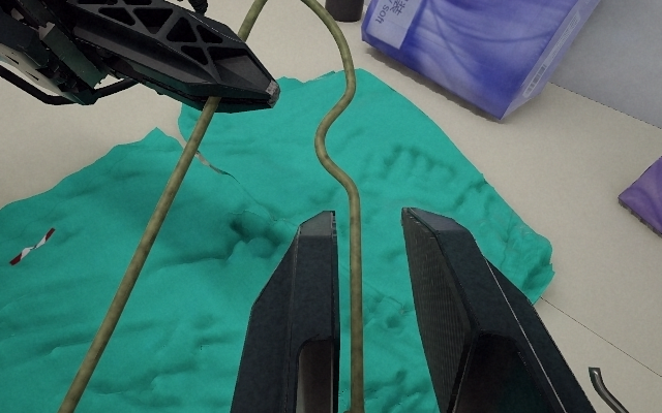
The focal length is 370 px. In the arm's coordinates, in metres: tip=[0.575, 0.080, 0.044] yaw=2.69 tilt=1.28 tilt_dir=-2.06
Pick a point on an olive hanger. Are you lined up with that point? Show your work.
Olive hanger: pixel (347, 99)
Spot straight below the gripper: (356, 259)
Offset right in the image ≈ -0.004 m
Offset up in the image ≈ 0.057 m
Image right, in the arm's axes = (cos(yaw), sin(yaw)) = (cos(2.69), sin(2.69)) = (-0.900, 0.436)
Image up, in the arm's axes = (-sin(yaw), cos(yaw)) = (-0.436, -0.900)
Move = offset right × image right + offset up × image up = -0.004 × (-0.900, 0.436) + 0.057 × (-0.436, -0.900) = (-0.021, -0.053) m
Target = tip + move = (0.575, 0.080) + (-0.021, -0.053) = (0.554, 0.027) m
Length of the move = √((-0.021)² + (-0.053)²) = 0.057 m
Lined up (within 0.02 m)? 0.057 ≥ 0.02, so no
